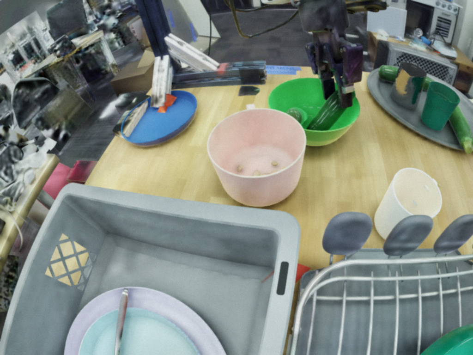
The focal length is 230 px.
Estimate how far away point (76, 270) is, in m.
0.258
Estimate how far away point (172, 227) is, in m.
0.229
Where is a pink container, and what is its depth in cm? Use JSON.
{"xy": [269, 127], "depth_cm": 35.0}
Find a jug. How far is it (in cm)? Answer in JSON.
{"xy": [404, 96], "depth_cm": 39.7}
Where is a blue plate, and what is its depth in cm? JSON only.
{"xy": [180, 115], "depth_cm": 49.9}
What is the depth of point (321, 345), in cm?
19.2
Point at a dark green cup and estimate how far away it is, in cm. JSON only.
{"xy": [440, 106], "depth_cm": 31.7}
